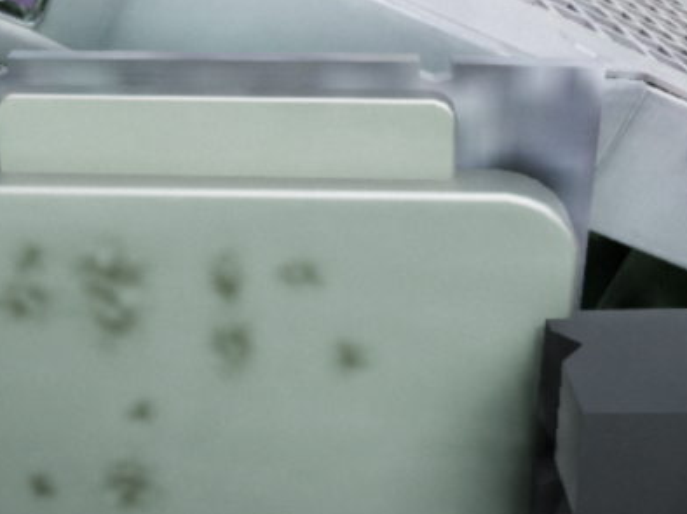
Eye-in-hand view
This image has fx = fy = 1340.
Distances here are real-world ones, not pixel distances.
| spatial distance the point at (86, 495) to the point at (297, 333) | 0.8 inches |
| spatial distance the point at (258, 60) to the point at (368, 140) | 0.3 inches |
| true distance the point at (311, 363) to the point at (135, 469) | 0.6 inches |
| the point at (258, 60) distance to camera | 3.2 inches |
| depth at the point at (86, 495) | 3.5 inches |
